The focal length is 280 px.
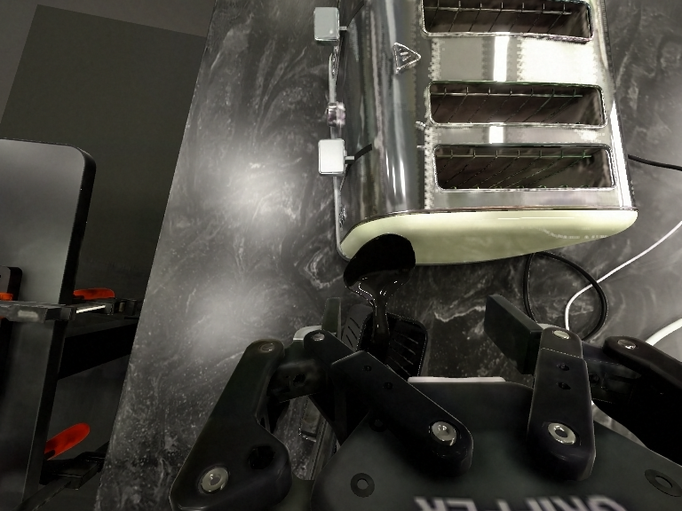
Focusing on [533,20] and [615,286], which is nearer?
[533,20]

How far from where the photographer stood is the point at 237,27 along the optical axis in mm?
389

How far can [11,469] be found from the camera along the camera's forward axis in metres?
0.305

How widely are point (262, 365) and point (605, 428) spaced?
95 mm

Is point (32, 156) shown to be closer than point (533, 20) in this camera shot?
No

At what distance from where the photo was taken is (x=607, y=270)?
1.277ft

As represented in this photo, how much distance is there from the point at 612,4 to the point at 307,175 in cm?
54.5

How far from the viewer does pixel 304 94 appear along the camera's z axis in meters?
0.385

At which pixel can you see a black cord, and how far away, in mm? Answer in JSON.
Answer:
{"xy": [603, 309], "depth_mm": 370}

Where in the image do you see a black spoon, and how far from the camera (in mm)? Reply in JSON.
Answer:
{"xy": [387, 256], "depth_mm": 221}

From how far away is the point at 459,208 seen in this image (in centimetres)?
19.8

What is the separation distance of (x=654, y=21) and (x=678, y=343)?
0.487 meters

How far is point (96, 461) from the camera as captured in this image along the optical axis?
368 millimetres

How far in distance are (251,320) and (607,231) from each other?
1.189 feet

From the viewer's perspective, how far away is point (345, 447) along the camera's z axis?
6.9cm

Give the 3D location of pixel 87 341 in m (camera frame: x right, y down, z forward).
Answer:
(-0.418, 0.143, 0.466)

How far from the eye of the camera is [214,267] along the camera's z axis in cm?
35.3

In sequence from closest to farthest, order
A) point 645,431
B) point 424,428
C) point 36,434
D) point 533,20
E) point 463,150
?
point 424,428
point 645,431
point 463,150
point 533,20
point 36,434

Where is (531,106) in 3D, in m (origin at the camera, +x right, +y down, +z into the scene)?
(0.165, -0.129, 0.245)
